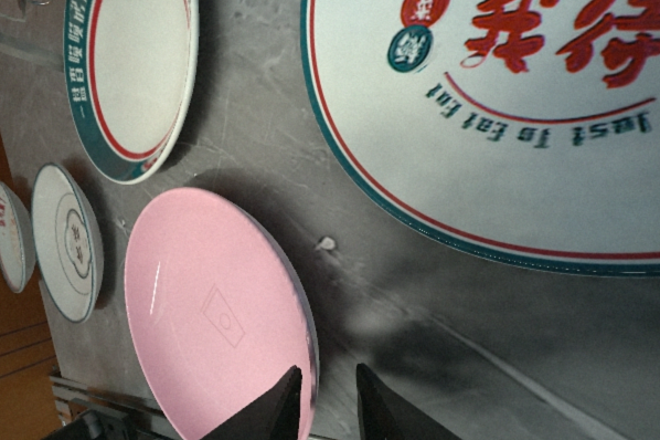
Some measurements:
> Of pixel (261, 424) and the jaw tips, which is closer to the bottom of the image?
pixel (261, 424)
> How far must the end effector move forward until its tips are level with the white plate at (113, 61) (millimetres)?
119 mm
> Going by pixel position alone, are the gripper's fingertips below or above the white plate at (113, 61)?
below
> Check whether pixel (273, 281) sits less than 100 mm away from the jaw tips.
yes
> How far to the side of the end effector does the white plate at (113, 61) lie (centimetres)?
left: 19 cm
